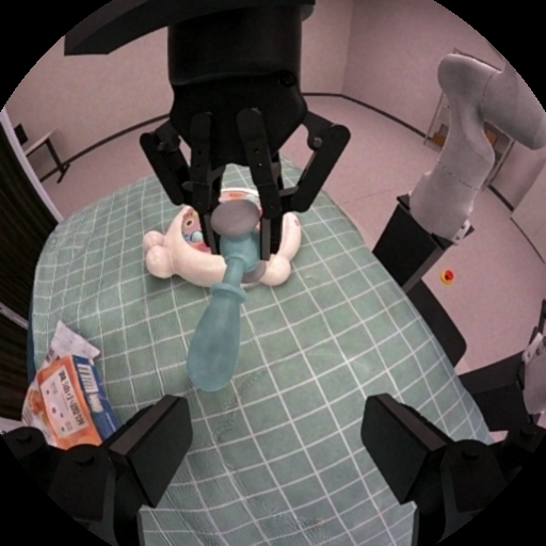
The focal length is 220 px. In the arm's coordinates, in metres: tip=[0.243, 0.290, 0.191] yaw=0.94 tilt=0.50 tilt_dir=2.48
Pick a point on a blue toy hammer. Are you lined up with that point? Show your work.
Blue toy hammer: at (211, 355)
Spot straight below the gripper: (271, 405)
Gap right in the picture ≈ -0.035 m
Gap up in the picture ≈ 0.033 m
Picture right, in the arm's axes = (cos(yaw), sin(yaw)) = (cos(0.94), sin(0.94)) = (0.590, 0.808)
Picture up, in the arm's axes = (-sin(yaw), cos(yaw)) = (-0.808, 0.590)
Move = gap right × picture right + gap up × picture up = -0.035 × (0.590, 0.808) + 0.033 × (-0.808, 0.590) = (-0.047, -0.009) m
New position = tip + move = (0.243, 0.290) + (-0.047, -0.009) = (0.196, 0.281) m
Length of the move = √((-0.047)² + (-0.009)²) = 0.048 m
Lined up (within 0.02 m)? 0.048 ≥ 0.02, so no
